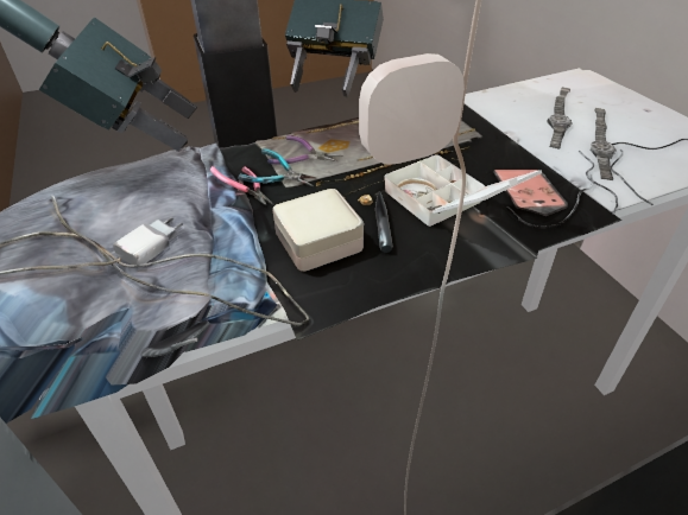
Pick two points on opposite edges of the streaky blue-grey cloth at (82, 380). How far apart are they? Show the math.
True span ~ 5.2 cm
Endpoints: (67, 357), (95, 399)
Span in pixels = sqrt((95 - 67)**2 + (399 - 357)**2) = 50 px
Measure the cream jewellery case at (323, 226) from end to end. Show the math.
True span ~ 11.2 cm
Endpoints: (280, 241), (358, 215)
Span in pixels = sqrt((358 - 280)**2 + (241 - 215)**2) = 82 px
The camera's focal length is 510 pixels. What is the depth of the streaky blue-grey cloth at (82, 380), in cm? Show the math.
Depth = focal length * true span / span in pixels = 510 * 5.2 / 50 = 53.0 cm
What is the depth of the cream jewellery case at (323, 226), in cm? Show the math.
Depth = focal length * true span / span in pixels = 510 * 11.2 / 82 = 69.7 cm
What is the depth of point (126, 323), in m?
0.559
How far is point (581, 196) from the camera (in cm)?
80.9
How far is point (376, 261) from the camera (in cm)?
68.9
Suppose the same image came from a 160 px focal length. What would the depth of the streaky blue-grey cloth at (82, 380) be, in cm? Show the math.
Depth = focal length * true span / span in pixels = 160 * 5.2 / 50 = 16.6 cm
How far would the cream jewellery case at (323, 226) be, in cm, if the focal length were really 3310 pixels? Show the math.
Depth = focal length * true span / span in pixels = 3310 * 11.2 / 82 = 452.1 cm
